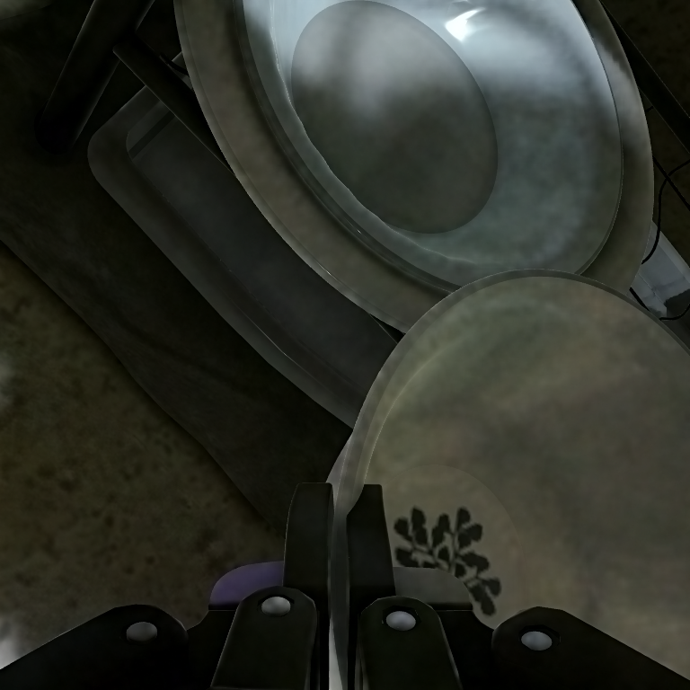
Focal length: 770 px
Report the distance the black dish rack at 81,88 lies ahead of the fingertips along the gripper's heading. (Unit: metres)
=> 0.138
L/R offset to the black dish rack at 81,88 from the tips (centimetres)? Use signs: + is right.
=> -9.0
